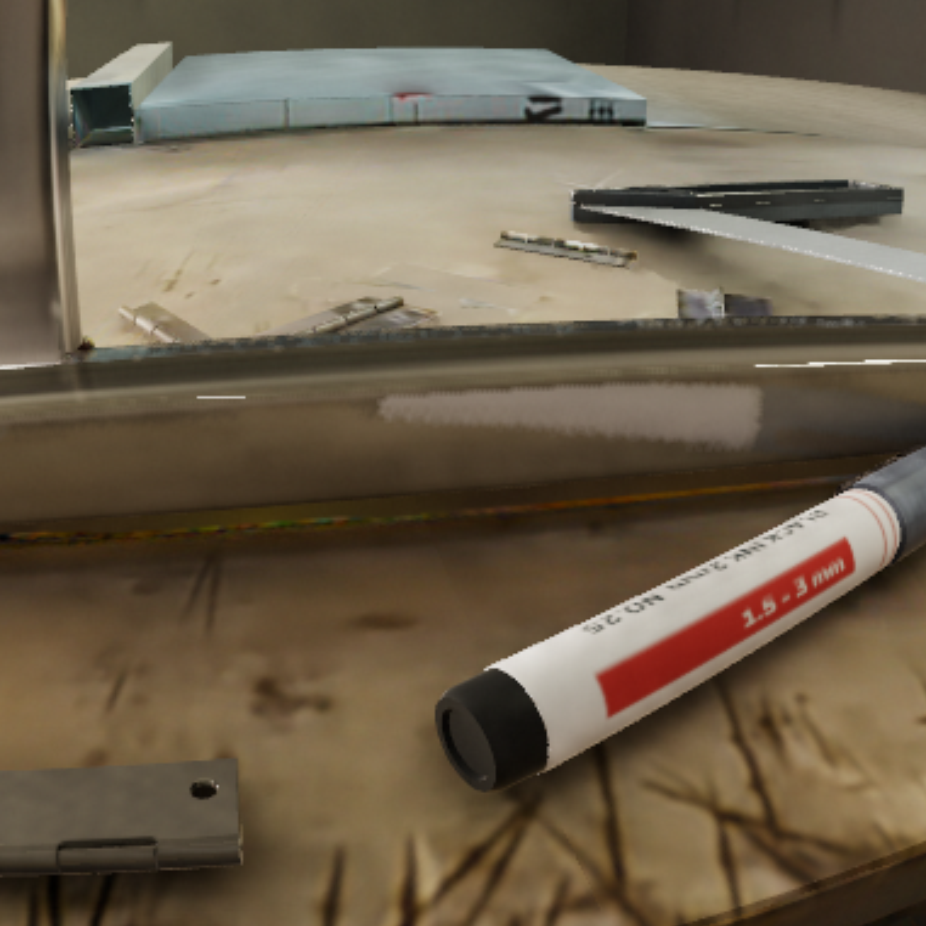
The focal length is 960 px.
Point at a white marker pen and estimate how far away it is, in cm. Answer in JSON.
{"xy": [560, 679], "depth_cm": 12.5}
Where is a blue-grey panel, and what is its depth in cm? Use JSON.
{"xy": [200, 110], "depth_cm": 60.8}
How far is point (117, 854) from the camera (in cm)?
10.3
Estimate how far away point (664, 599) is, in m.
0.140
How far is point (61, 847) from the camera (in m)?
0.103
